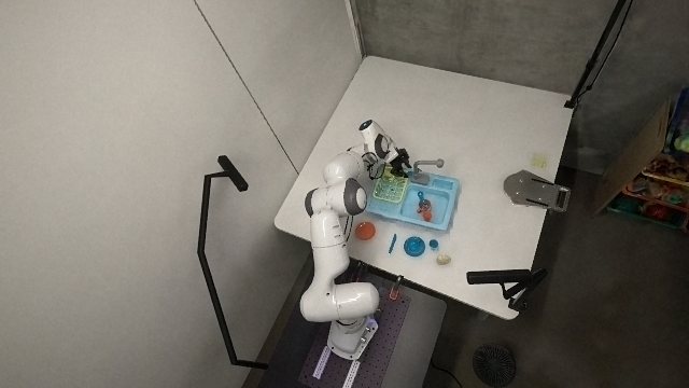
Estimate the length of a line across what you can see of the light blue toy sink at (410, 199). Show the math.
Actual span ≈ 28.5 cm
Endpoints: (405, 221), (421, 160)
Span in pixels = √((421 − 405)² + (221 − 160)²) = 63 px
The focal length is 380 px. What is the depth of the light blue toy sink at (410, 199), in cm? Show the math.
Distance = focal length × actual span ÷ span in pixels = 380 × 28.5 ÷ 63 = 171.9 cm
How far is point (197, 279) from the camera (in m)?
1.55
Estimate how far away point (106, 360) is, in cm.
125.1
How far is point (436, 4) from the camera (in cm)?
185.6
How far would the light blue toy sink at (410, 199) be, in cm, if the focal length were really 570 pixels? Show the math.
Distance = focal length × actual span ÷ span in pixels = 570 × 28.5 ÷ 63 = 257.9 cm
